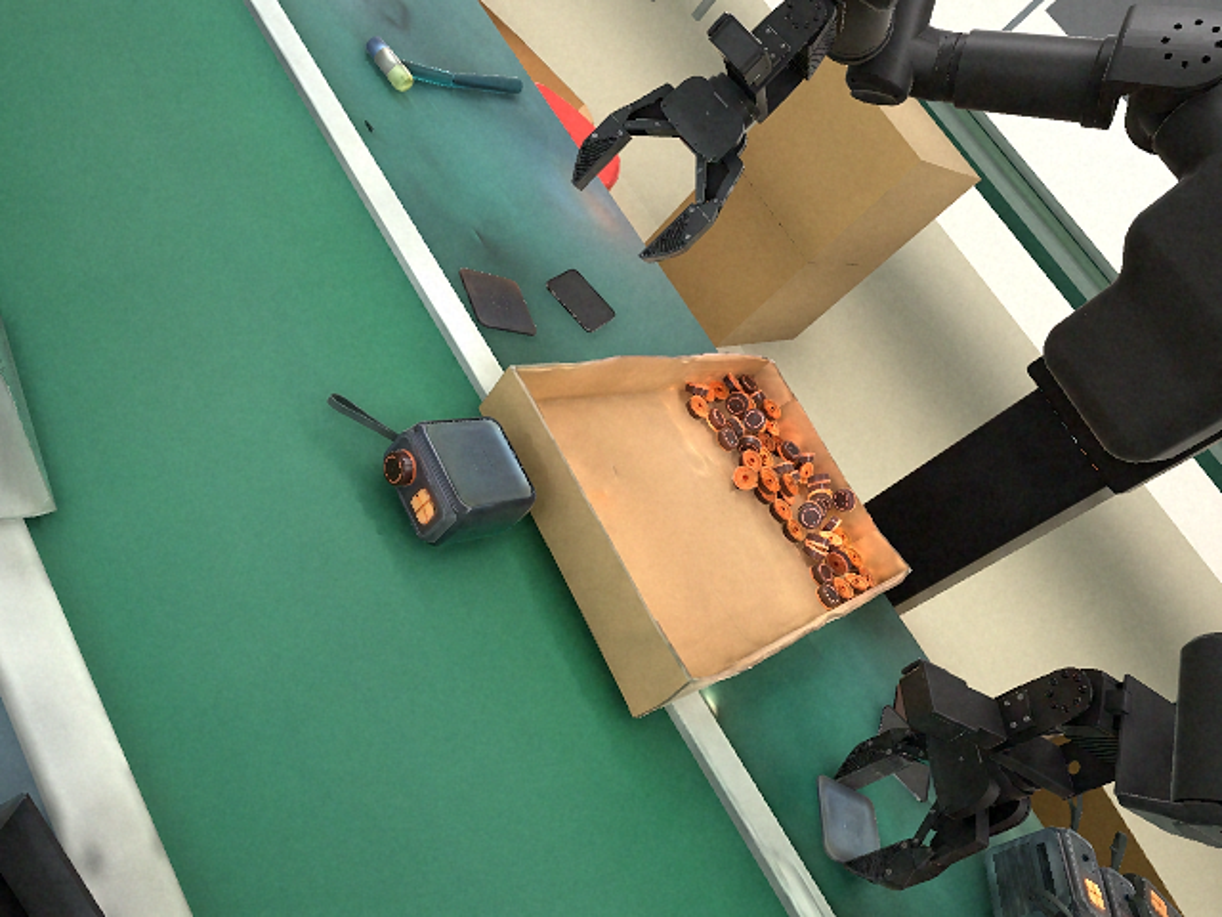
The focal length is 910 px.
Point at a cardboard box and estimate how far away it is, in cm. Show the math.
Location: (728, 581)
Endpoints: (626, 355), (776, 652)
Apparent span = sqrt((776 - 626)**2 + (652 - 355)**2) = 333 px
Actual span ~ 32.5 cm
Depth = focal length * actual span / apparent span = 910 * 32.5 / 333 = 88.8 cm
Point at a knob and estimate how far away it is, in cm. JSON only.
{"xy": [741, 407], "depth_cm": 106.3}
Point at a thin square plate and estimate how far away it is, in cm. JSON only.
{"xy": [487, 295], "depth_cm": 90.3}
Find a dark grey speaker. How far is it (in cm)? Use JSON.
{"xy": [478, 472], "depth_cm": 68.8}
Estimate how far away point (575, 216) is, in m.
1.125
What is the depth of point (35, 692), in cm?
46.0
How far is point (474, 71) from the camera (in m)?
1.174
